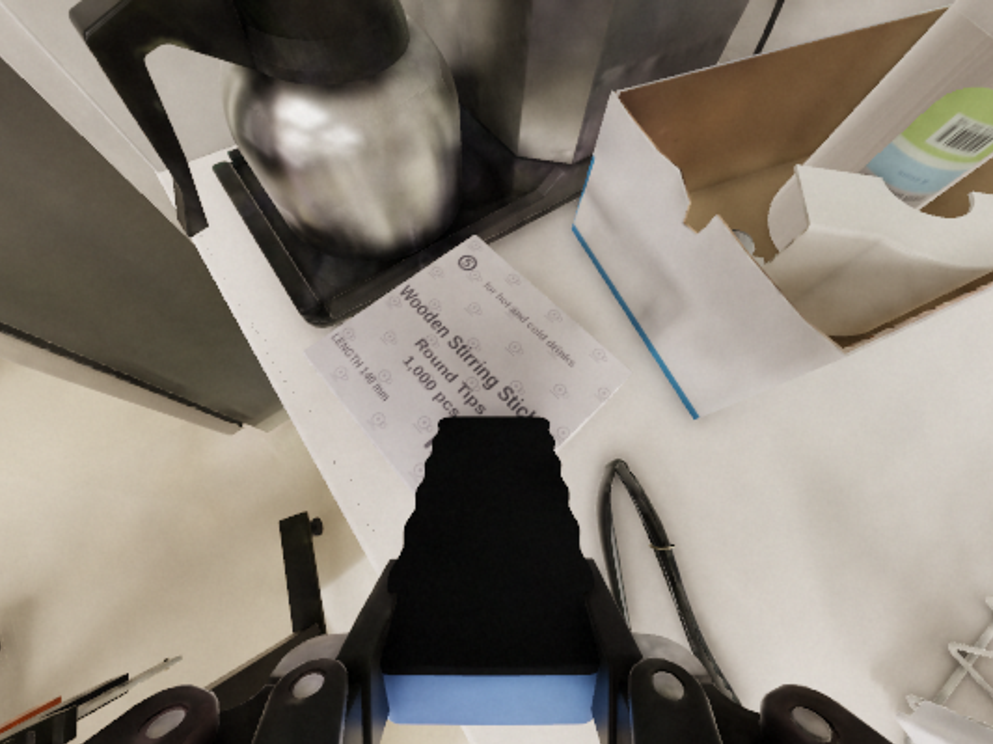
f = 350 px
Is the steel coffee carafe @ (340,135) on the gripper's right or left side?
Left.

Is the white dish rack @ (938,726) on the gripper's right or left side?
Right.

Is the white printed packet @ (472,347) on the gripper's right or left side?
Left.

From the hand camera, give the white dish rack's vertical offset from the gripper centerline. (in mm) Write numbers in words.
One hundred eight millimetres down.

